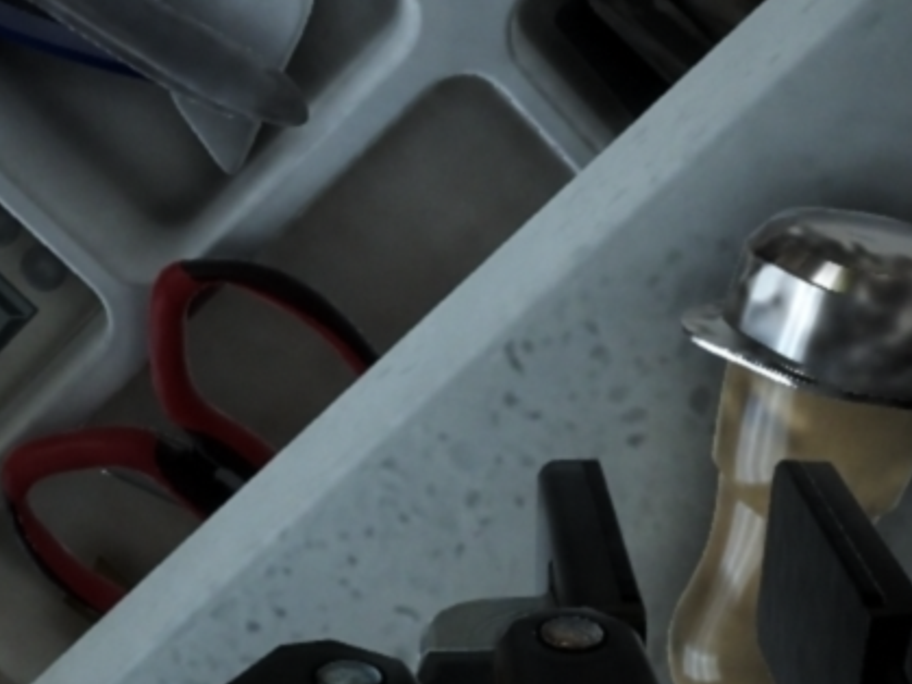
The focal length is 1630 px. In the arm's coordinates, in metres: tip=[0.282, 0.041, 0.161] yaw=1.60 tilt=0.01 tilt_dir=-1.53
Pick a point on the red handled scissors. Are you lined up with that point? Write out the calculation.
Red handled scissors: pixel (177, 469)
Where the gripper would land: (605, 334)
Offset right in the picture ≈ -0.081 m
Offset up in the picture ≈ -0.065 m
Picture right, in the arm's axes = (cos(yaw), sin(yaw)) = (cos(1.60), sin(1.60)) = (-0.029, 1.000)
Picture up, in the arm's axes = (-sin(yaw), cos(yaw)) = (-1.000, -0.029)
Move = offset right * picture right + offset up * picture up = -0.081 * (-0.029, 1.000) + (-0.065) * (-1.000, -0.029) = (0.067, -0.079) m
Target = tip + move = (0.282, 0.041) + (0.067, -0.079) = (0.349, -0.038) m
Distance to move = sqrt(0.067^2 + (-0.079)^2) = 0.104 m
Lined up (within 0.02 m)? 0.104 >= 0.02, so no
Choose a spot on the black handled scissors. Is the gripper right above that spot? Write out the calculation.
Black handled scissors: pixel (153, 46)
Where the gripper would land: (605, 334)
Offset right in the picture ≈ -0.082 m
Offset up in the picture ≈ 0.025 m
Picture right, in the arm's axes = (cos(yaw), sin(yaw)) = (cos(1.60), sin(1.60)) = (-0.029, 1.000)
Picture up, in the arm's axes = (-sin(yaw), cos(yaw)) = (-1.000, -0.029)
Move = offset right * picture right + offset up * picture up = -0.082 * (-0.029, 1.000) + 0.025 * (-1.000, -0.029) = (-0.023, -0.083) m
Target = tip + move = (0.282, 0.041) + (-0.023, -0.083) = (0.259, -0.042) m
Distance to move = sqrt((-0.023)^2 + (-0.083)^2) = 0.086 m
Lined up (within 0.02 m)? 0.086 >= 0.02, so no
